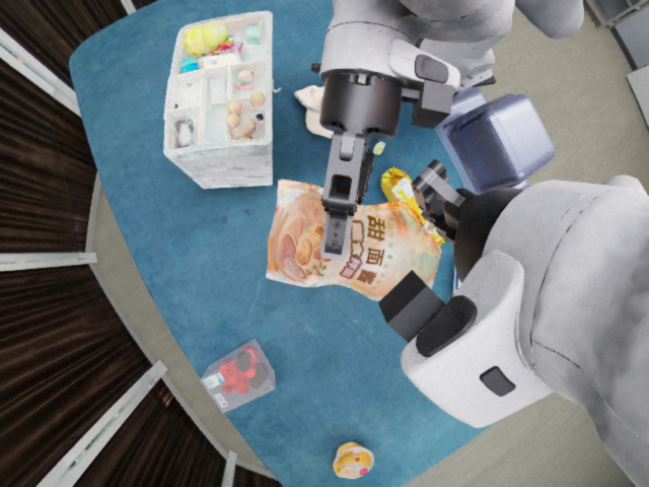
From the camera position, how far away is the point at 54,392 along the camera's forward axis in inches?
22.06

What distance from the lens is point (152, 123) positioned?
1.845ft

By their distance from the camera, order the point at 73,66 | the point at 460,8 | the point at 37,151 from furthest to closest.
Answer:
the point at 37,151 → the point at 73,66 → the point at 460,8

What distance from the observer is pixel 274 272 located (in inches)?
13.21

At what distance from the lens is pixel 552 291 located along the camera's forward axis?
8.3 centimetres

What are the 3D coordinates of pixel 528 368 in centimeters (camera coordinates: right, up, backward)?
(8.4, -5.2, -10.6)

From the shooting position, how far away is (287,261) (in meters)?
0.32

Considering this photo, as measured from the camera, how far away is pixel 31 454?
1.212 ft

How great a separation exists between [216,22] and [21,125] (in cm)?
78.7

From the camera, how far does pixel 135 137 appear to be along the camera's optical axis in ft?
1.82

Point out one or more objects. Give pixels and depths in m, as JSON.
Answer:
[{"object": "orange jelly cup", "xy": [351, 468], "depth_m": 0.571}, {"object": "yellow round toy", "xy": [199, 42], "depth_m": 0.347}, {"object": "clear box", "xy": [233, 387], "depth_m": 0.507}, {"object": "peach toy", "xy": [242, 119], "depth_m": 0.358}]

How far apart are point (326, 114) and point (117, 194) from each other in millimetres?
506

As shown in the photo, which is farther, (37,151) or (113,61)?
(37,151)

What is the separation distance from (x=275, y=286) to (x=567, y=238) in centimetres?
55.2

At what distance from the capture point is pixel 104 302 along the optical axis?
42.74 inches

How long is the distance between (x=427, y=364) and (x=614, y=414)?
0.08m

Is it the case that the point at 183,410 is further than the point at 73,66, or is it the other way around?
the point at 183,410

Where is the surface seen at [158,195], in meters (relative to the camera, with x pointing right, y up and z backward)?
(-0.325, 0.094, -0.564)
